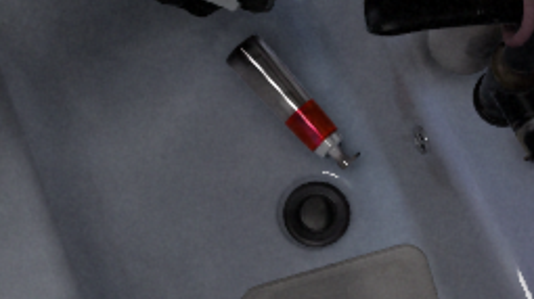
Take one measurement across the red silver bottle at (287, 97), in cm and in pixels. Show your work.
True size ≈ 15.2 cm
Edge pixels: (238, 45), (351, 165)
Size in pixels = √((351 − 238)² + (165 − 45)²) = 165 px
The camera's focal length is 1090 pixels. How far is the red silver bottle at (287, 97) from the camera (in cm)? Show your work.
Depth = focal length × true size ÷ size in pixels = 1090 × 15.2 ÷ 165 = 100.4 cm
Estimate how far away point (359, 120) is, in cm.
103.5
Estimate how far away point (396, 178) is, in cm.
101.0
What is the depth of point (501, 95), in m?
0.845
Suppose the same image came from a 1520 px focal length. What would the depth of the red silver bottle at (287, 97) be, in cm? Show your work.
Depth = focal length × true size ÷ size in pixels = 1520 × 15.2 ÷ 165 = 140.0 cm
